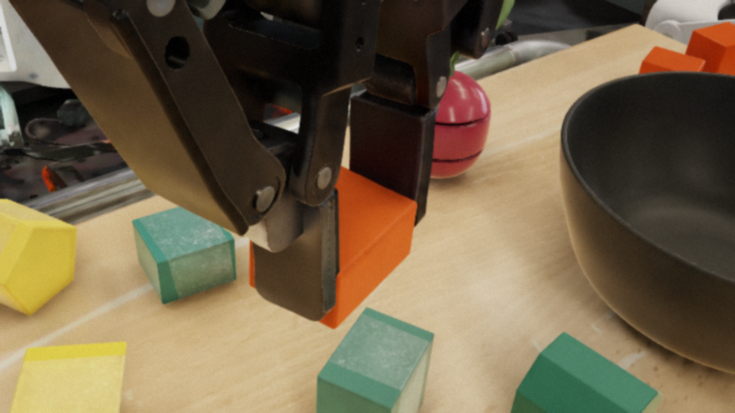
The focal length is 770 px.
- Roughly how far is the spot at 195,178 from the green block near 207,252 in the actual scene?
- 201 millimeters.
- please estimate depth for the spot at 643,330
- 310 millimeters.
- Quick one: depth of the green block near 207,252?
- 320 millimeters.
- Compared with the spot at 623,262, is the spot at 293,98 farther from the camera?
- No.
